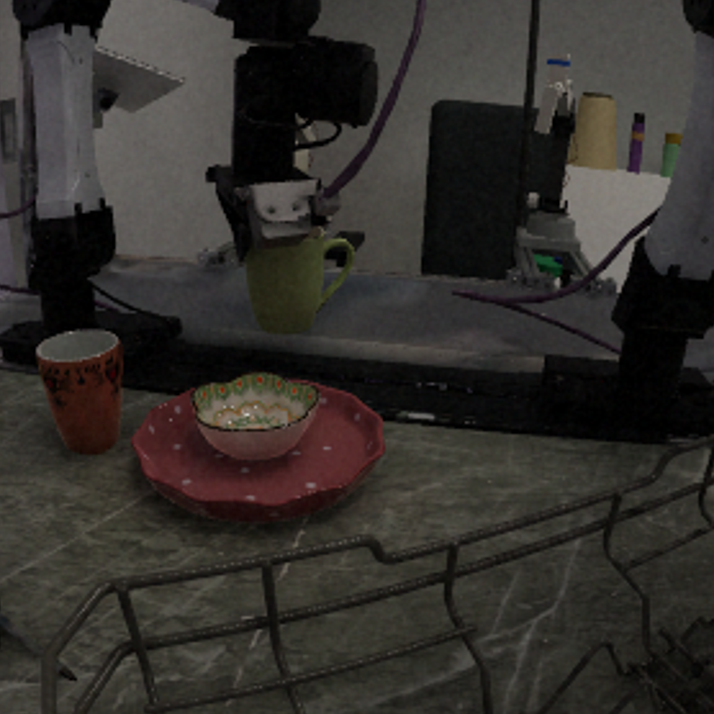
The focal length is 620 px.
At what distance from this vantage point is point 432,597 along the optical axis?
0.339m

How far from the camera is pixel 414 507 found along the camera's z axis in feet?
1.394

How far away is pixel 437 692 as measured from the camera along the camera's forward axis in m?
0.273

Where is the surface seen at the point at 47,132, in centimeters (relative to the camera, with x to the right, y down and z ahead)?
(-31.7, -22.2, 54.2)

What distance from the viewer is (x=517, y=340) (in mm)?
751

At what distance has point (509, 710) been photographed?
260 millimetres

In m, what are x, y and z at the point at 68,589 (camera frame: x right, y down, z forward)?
(-0.177, 0.139, 0.328)

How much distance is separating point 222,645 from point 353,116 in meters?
0.389

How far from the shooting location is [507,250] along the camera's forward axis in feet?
5.598

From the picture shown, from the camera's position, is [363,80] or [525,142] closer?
[363,80]

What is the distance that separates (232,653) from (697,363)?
64.7 cm

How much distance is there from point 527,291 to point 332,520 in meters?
0.701

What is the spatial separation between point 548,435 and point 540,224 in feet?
2.545

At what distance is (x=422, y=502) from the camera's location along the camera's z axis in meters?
0.431

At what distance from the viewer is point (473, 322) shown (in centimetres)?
81.8

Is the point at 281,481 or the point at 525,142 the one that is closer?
the point at 281,481

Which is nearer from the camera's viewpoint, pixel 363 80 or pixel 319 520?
pixel 319 520
